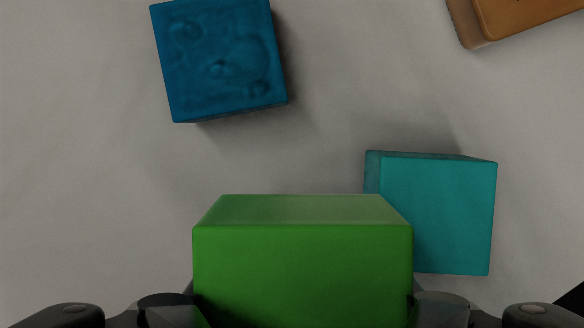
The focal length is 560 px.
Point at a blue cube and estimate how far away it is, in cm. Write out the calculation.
Location: (205, 68)
Endpoints: (161, 66), (277, 43)
Size in pixels = √((277 - 161)² + (66 - 43)²) = 118 px
Physical size ≈ 5.3 cm
Distance = focal length × physical size / size in pixels = 560 × 5.3 / 118 = 25.2 cm
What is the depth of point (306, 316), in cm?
13.7
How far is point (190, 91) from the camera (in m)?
0.252
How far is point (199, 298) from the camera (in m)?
0.135
